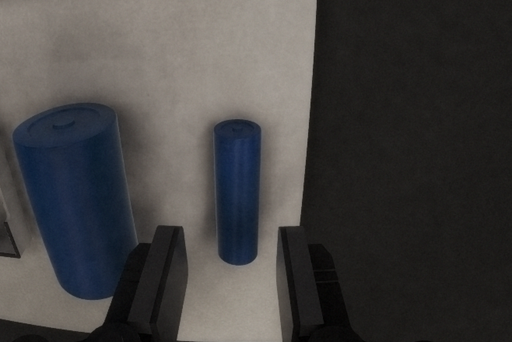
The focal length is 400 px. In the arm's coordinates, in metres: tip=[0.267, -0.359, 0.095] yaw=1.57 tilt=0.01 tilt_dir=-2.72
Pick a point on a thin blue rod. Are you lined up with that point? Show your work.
Thin blue rod: pixel (237, 246)
Spot straight below the gripper: (232, 222)
Offset right in the picture ≈ 0.002 m
Offset up in the picture ≈ -0.011 m
Picture right, in the arm's axes = (cos(yaw), sin(yaw)) = (cos(1.57), sin(1.57)) = (0.001, 1.000)
Picture up, in the arm's axes = (-sin(yaw), cos(yaw)) = (-1.000, 0.001)
Move = offset right × picture right + offset up × picture up = 0.002 × (0.001, 1.000) + (-0.011) × (-1.000, 0.001) = (0.011, 0.002) m
Goal = tip + move = (0.267, -0.359) + (0.011, 0.002) = (0.278, -0.357) m
Distance to move = √(0.011² + 0.002²) = 0.011 m
Lined up (within 0.02 m)? 0.011 < 0.02, so yes
